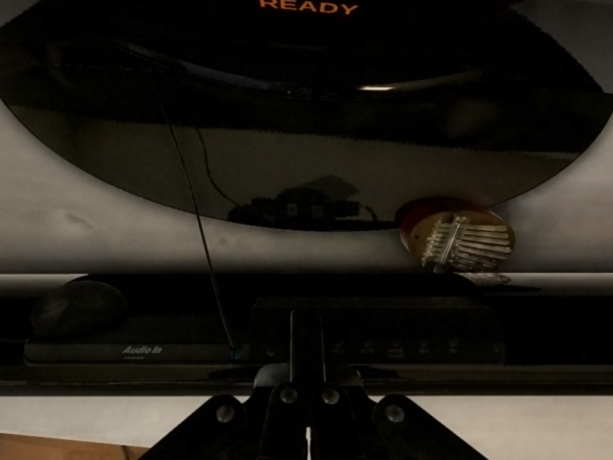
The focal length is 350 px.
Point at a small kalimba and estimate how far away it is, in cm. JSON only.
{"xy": [433, 236], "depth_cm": 20.8}
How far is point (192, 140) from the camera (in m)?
0.22
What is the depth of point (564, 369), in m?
0.16
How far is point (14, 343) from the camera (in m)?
0.16
